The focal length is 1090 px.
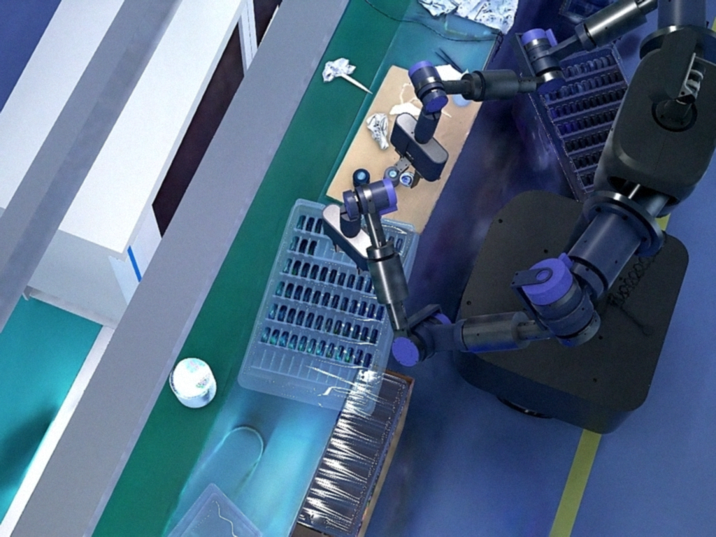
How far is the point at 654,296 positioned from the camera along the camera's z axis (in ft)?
10.369

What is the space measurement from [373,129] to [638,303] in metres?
0.956

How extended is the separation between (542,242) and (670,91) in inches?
48.94

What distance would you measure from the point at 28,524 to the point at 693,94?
1.414 m

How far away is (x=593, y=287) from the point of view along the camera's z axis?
2104 mm

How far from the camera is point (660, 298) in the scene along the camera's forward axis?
315.9 centimetres

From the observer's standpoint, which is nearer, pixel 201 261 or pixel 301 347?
pixel 201 261

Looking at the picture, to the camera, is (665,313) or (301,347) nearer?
(301,347)

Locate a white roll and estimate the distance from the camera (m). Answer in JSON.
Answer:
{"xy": [195, 389], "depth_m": 2.504}

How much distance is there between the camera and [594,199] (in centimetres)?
217.9

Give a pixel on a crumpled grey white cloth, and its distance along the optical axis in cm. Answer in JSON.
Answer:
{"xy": [373, 123], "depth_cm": 283.9}

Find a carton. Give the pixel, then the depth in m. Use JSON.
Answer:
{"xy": [405, 410], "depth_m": 3.005}

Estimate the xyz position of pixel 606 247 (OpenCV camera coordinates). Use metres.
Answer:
(0.484, -0.042, 2.121)

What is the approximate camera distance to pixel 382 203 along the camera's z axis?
7.447 feet

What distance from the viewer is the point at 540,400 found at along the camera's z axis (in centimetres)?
320.7

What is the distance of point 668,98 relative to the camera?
2009mm

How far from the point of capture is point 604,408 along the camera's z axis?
10.047 ft

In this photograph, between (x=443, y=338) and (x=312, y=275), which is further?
(x=312, y=275)

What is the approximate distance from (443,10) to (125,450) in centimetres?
195.8

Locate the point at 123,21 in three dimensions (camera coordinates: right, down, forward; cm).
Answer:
(-33.3, -35.1, 154.7)
